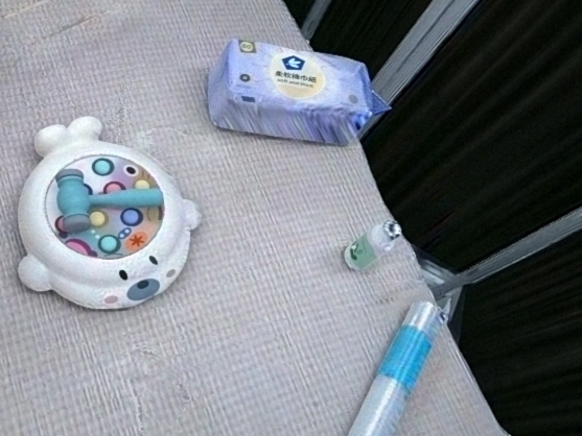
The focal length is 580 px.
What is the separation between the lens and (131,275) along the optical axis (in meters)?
0.669

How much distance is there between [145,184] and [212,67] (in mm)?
247

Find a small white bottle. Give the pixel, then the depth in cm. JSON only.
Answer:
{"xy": [362, 246], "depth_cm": 77.4}

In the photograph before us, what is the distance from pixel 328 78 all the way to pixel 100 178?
34.8cm

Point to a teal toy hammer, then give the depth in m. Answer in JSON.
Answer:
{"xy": [73, 189], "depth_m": 0.640}

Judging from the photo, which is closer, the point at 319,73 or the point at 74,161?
the point at 74,161

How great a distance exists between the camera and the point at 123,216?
0.682 metres

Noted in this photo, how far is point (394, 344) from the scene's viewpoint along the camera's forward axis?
2.478 ft

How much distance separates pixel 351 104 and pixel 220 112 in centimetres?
18.5

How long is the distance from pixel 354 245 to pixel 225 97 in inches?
10.50

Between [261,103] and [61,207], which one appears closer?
[61,207]

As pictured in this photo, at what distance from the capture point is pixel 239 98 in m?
0.772

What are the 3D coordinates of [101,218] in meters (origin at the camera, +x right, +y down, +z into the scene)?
(-0.221, 0.000, 0.669)

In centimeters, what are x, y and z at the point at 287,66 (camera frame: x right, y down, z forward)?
(-0.5, -21.3, 81.3)

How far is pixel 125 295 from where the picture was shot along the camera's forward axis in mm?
667

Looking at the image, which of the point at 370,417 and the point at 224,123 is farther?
the point at 224,123

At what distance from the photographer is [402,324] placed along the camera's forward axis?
77.9 centimetres

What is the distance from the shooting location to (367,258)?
0.781 metres

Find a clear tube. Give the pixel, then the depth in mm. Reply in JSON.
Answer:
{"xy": [371, 435], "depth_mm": 676}

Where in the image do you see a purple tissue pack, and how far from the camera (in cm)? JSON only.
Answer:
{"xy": [284, 82], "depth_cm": 79.9}

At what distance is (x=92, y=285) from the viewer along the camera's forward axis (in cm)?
65.5
